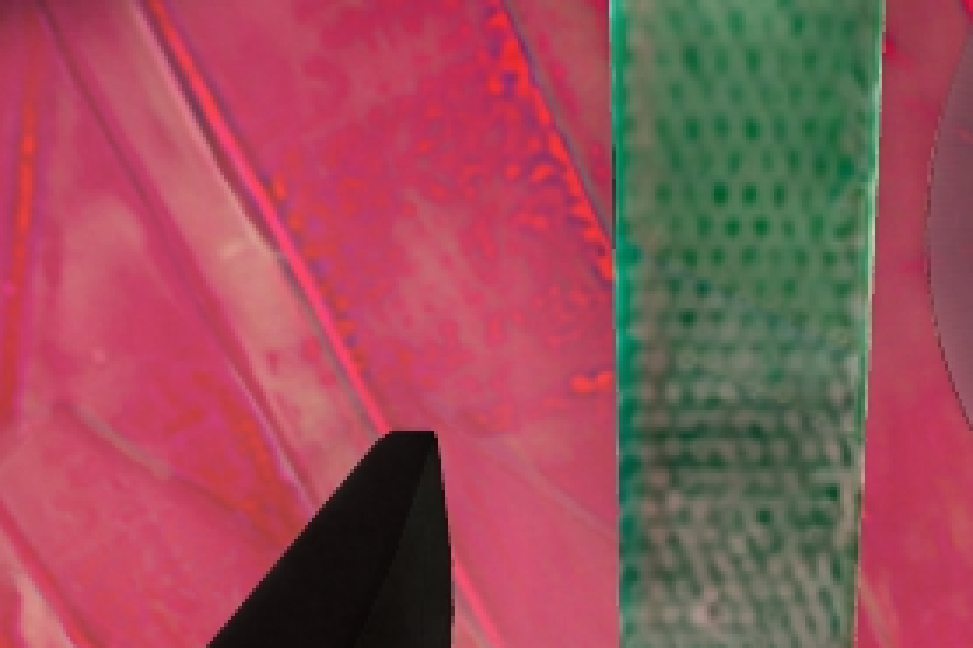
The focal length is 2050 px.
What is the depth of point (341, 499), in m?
0.110
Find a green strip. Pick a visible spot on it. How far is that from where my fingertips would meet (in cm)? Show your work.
Where the fingertips would meet: pixel (771, 501), depth ~ 12.5 cm
Green strip: pixel (698, 89), depth ~ 11.4 cm
Ahead = object depth - fingertip depth = 11.4 - 12.5 = -1.1 cm
Right of the fingertips ~ -0.4 cm
Down from the fingertips ~ -2.3 cm
Straight-line distance = sqrt(ahead**2 + right**2 + down**2) = sqrt((-1.1)**2 + (-0.4)**2 + (-2.3)**2) = 2.6 cm
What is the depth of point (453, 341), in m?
0.197
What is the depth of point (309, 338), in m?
0.196
